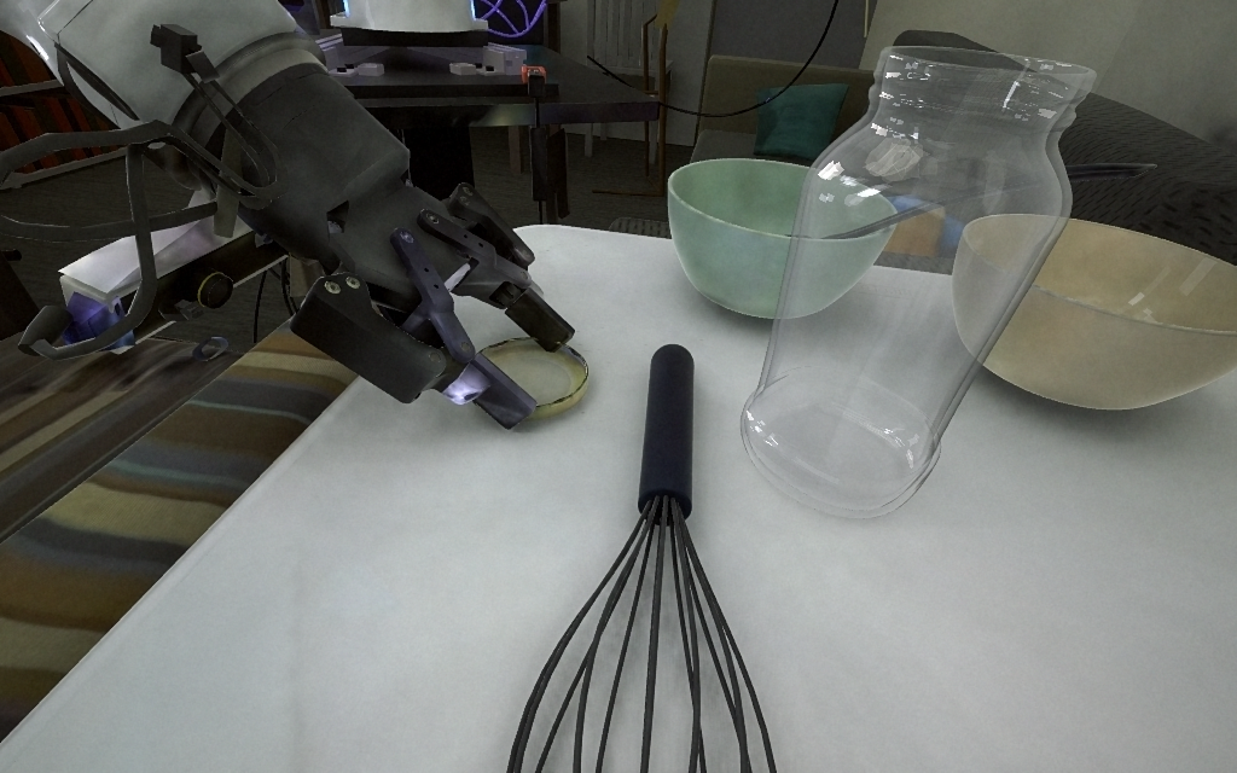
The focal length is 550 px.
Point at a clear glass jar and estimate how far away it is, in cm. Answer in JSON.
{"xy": [910, 298], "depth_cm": 17.5}
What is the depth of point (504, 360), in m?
0.321
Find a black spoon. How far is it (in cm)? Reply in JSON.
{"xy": [1108, 173], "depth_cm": 23.9}
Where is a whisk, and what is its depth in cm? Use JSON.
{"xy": [677, 447], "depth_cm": 23.2}
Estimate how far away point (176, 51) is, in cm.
14.9
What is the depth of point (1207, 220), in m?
0.568
